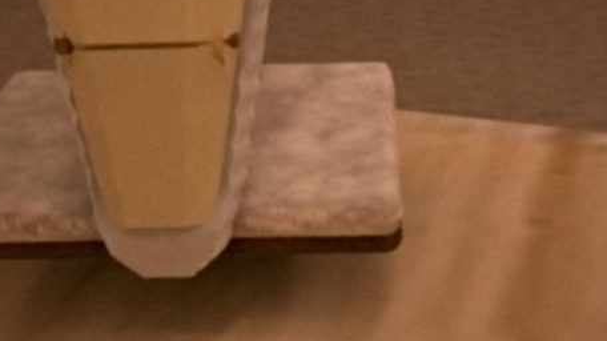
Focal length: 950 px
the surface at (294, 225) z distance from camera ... 7.9in.
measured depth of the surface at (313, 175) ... 8.1in.
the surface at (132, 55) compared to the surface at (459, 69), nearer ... The surface at (132, 55).
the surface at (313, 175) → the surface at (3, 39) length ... 57.8in.
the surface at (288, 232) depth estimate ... 7.9in.
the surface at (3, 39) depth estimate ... 61.8in.
